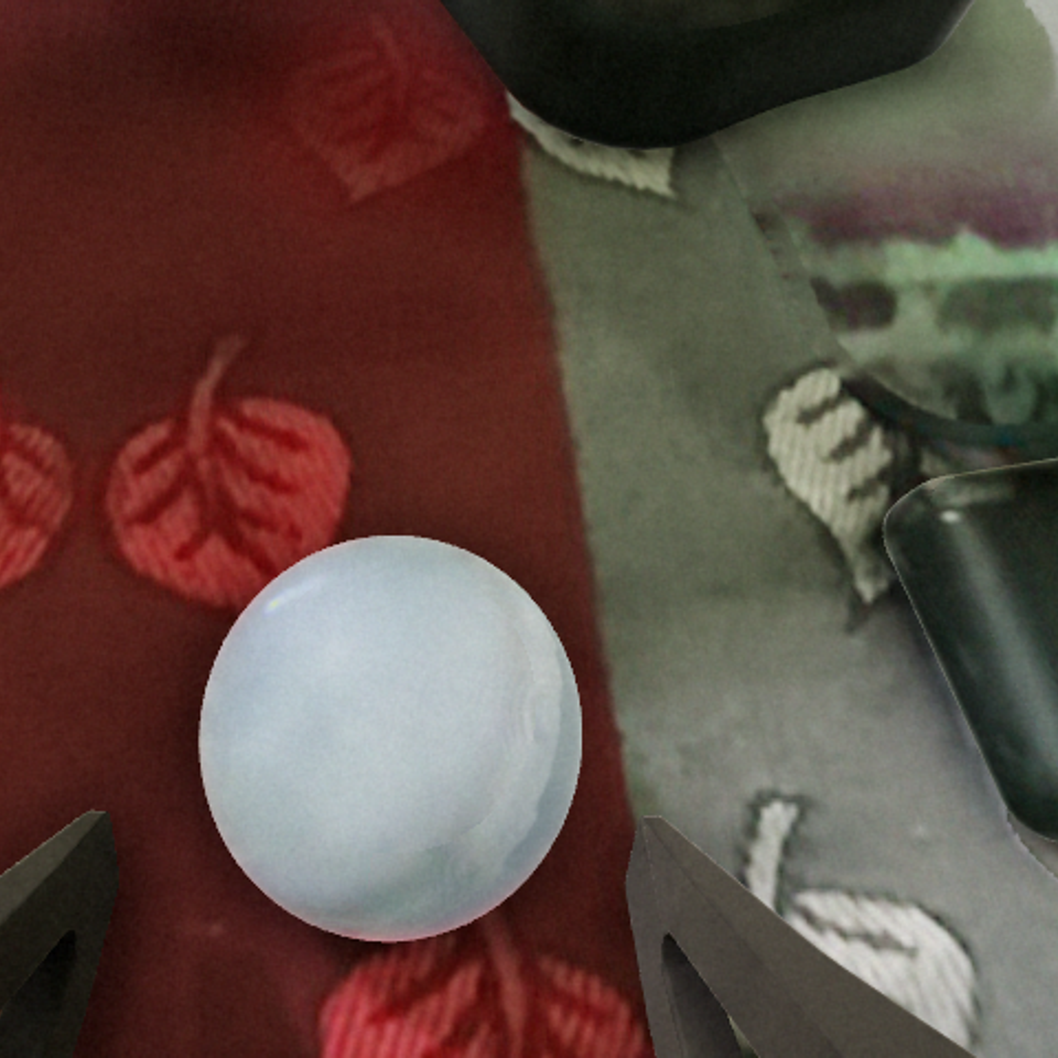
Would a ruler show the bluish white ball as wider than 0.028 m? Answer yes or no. yes
